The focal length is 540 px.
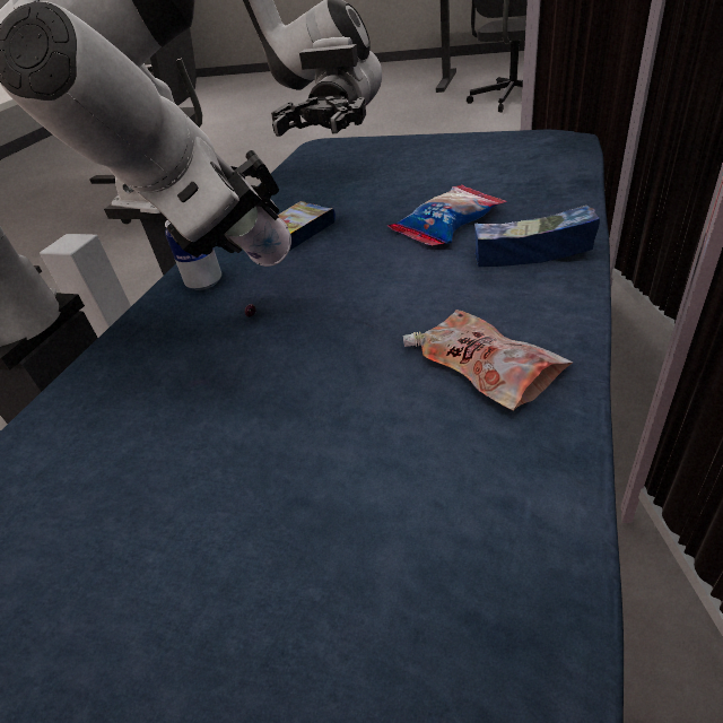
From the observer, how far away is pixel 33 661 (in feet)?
1.490

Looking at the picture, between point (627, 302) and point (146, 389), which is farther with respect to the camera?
point (627, 302)

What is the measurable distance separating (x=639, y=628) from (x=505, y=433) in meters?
0.792

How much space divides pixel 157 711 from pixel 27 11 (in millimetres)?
524

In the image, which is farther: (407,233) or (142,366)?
(407,233)

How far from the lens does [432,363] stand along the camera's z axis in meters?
0.685

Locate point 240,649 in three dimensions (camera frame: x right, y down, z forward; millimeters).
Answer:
(-99, 235, 440)

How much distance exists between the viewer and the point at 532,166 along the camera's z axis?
3.717ft

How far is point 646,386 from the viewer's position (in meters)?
1.589

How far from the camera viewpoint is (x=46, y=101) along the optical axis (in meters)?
0.389

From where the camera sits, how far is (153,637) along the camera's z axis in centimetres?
45.7

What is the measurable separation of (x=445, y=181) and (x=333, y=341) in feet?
1.849

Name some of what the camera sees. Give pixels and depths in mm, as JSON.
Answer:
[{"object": "orange spout pouch", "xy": [481, 350], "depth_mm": 651}, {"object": "long blue box", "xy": [536, 243], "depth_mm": 816}]

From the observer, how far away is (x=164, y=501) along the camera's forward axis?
569mm

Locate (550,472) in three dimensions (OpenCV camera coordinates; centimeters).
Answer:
(18.8, 11.0, 53.4)

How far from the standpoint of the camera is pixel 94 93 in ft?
1.304

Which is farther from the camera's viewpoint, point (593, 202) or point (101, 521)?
point (593, 202)

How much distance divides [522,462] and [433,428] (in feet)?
0.336
